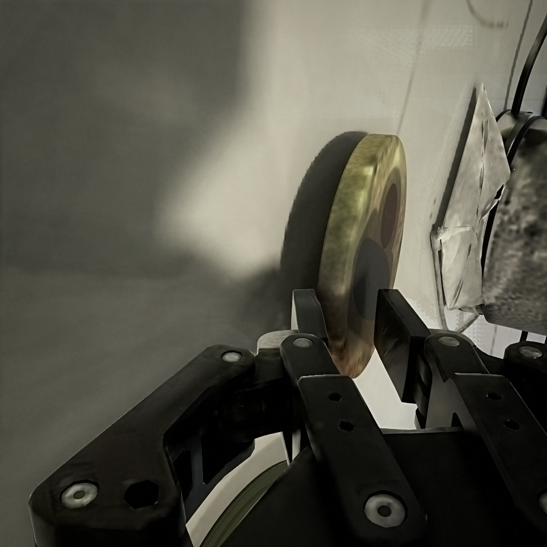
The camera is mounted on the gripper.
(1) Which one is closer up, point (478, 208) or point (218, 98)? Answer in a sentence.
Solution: Point (218, 98) sits closer.
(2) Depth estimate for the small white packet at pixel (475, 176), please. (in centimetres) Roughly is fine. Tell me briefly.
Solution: Depth: 30 cm.
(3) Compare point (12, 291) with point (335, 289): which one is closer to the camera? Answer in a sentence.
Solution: The nearer one is point (12, 291).
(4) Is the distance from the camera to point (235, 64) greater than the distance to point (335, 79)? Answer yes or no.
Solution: No
